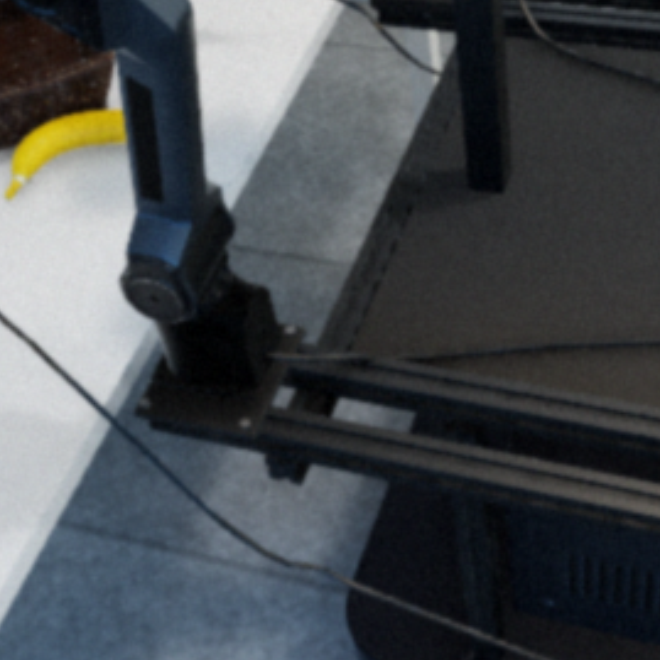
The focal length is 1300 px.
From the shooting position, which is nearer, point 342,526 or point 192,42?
point 192,42

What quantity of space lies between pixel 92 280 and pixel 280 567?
76.4 cm

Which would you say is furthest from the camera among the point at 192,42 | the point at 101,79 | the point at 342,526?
the point at 342,526

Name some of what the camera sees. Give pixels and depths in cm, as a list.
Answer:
- yellow banana [84,133]: 133.1 cm

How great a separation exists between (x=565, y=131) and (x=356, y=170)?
1111 mm

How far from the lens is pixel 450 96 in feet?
4.53

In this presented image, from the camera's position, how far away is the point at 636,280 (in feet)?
3.82

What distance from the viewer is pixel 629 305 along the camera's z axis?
45.10 inches

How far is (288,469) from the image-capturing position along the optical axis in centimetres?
110.1

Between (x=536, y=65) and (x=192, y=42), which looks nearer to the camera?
(x=192, y=42)

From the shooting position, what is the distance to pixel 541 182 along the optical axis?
1.26 meters

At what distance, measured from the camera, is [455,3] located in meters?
1.11

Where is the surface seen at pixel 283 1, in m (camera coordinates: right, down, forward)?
(-0.054, -0.380, 1.483)

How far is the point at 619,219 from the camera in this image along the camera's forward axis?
1217 millimetres

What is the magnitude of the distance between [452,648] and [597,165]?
1.991ft

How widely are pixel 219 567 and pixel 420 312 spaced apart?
0.82m

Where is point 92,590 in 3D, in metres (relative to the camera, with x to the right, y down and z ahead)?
(-0.341, 0.372, 1.885)

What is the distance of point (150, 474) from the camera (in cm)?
200.5
